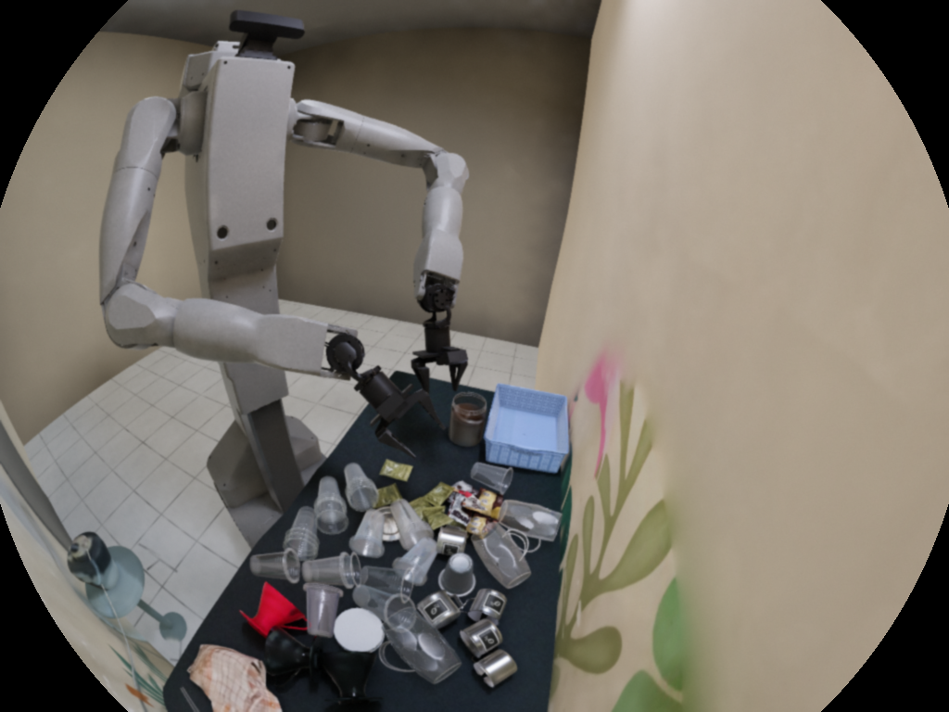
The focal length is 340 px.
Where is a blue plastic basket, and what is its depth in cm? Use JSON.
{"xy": [524, 421], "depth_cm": 100.2}
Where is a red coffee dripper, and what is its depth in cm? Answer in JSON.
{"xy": [279, 612], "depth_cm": 36.6}
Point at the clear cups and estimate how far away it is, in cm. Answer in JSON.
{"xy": [325, 603], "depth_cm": 41.6}
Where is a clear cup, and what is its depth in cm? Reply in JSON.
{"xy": [274, 565], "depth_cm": 45.1}
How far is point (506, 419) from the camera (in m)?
1.00
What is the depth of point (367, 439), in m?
0.85
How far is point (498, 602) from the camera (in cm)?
46.8
